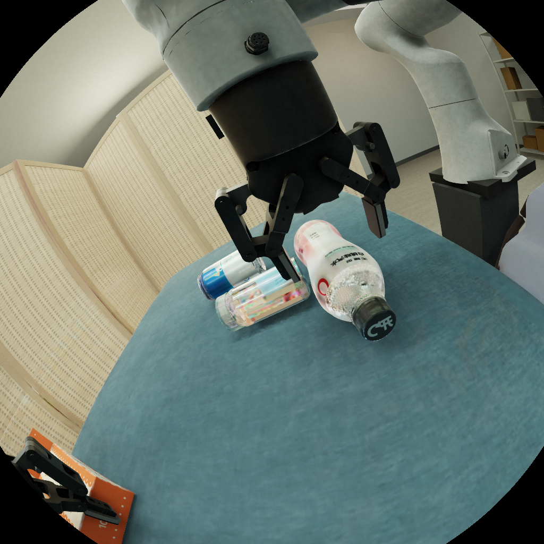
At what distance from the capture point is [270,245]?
0.172 meters

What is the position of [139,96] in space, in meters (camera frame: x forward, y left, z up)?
(0.781, 0.713, 0.942)

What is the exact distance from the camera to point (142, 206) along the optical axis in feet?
3.621

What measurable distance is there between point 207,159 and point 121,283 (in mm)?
778

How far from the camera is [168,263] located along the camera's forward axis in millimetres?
1255

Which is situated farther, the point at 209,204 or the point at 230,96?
the point at 209,204

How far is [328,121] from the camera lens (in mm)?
105

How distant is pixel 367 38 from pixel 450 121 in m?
0.226

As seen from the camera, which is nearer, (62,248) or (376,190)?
(376,190)

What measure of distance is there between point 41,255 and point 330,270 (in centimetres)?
104.0

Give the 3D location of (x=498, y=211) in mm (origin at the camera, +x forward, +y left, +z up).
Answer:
(239, -406, 109)

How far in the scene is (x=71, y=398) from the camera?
0.503 m

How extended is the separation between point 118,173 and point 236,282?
48.01 inches

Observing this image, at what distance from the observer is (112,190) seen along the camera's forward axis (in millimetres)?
1069

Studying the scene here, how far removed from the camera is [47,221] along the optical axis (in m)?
0.577

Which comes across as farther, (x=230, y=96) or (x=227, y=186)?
(x=227, y=186)

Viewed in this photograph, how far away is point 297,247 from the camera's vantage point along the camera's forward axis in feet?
0.966
